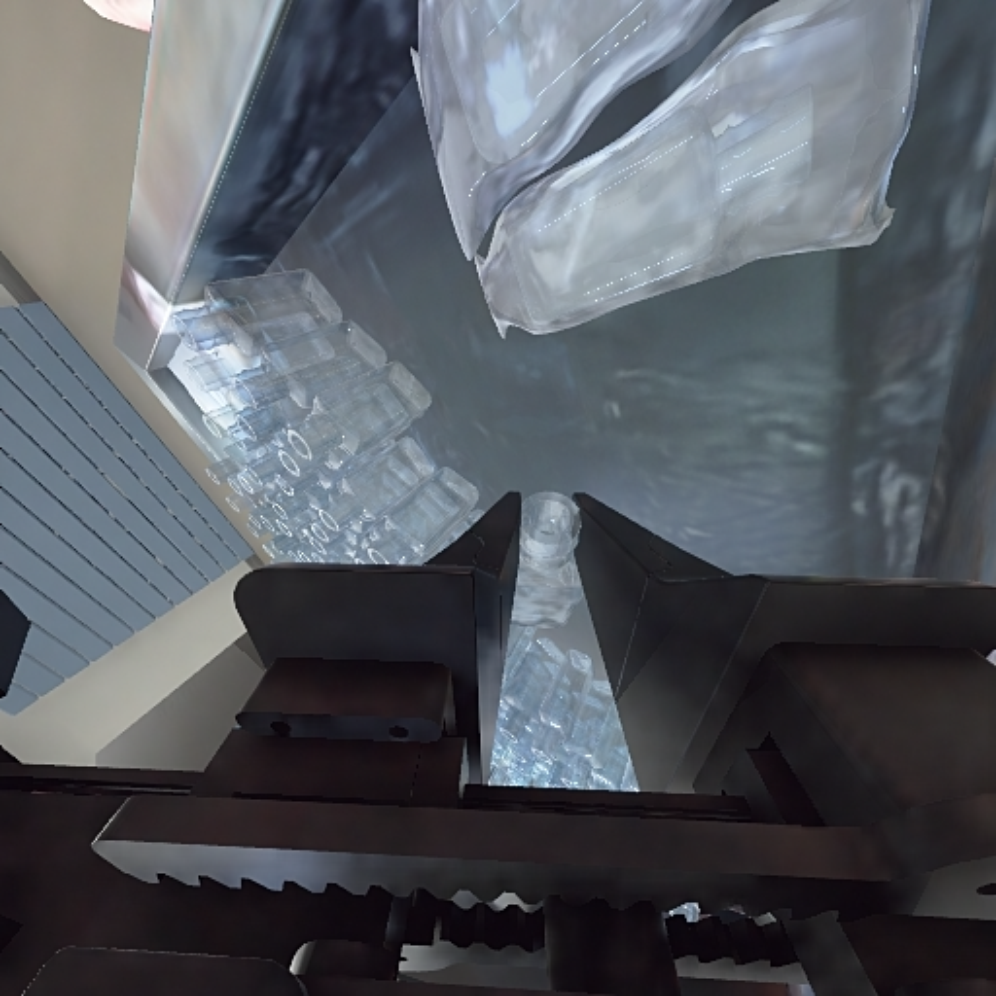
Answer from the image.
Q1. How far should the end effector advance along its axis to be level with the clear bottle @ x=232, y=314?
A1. 96 millimetres ahead.

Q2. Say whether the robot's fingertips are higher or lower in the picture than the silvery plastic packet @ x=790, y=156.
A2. In the picture, the robot's fingertips appear lower than the silvery plastic packet @ x=790, y=156.

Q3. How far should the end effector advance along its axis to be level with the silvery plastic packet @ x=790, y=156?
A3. 11 millimetres ahead.

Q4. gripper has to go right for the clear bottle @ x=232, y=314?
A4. nope

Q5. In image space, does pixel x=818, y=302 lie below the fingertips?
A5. Nope.

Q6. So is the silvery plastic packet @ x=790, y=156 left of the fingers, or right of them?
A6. That's right.

